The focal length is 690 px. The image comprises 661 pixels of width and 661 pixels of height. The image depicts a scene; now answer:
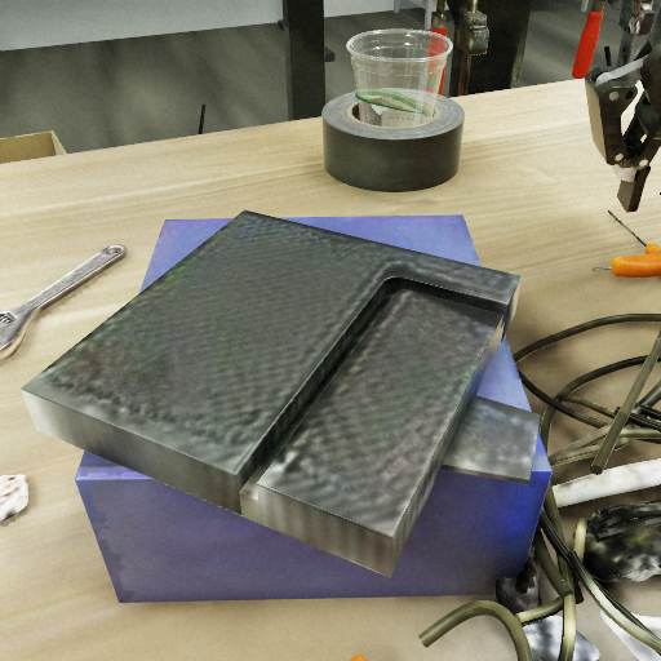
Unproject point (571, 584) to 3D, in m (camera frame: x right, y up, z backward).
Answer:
(0.094, -0.099, -0.268)

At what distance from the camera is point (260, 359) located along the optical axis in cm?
26.1

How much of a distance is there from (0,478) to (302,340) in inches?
7.15

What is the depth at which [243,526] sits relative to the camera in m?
0.261

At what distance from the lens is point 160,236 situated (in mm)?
375

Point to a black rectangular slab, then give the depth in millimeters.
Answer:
[335, 390], 247 millimeters

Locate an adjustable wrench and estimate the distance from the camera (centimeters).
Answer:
(102, 261), 50.1 centimeters

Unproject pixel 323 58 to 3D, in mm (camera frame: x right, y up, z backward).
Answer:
(-18, 674, -1705)

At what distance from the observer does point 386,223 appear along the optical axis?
1.261ft

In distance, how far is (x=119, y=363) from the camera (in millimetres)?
259

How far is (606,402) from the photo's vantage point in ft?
1.271

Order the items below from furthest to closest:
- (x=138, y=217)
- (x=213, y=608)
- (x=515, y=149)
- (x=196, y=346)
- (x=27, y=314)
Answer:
(x=515, y=149), (x=138, y=217), (x=27, y=314), (x=213, y=608), (x=196, y=346)

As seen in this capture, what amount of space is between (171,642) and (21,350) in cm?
22.8

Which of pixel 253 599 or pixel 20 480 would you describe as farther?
pixel 20 480

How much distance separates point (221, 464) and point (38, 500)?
16.4 centimetres

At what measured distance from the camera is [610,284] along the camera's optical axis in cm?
48.0

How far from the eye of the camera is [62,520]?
0.327m

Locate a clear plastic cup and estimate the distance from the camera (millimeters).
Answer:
(382,70), 558 millimeters

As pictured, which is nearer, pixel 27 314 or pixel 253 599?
pixel 253 599

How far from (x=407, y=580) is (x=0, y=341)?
0.937 ft

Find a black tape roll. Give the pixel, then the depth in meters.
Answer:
(373,169), 0.585 meters
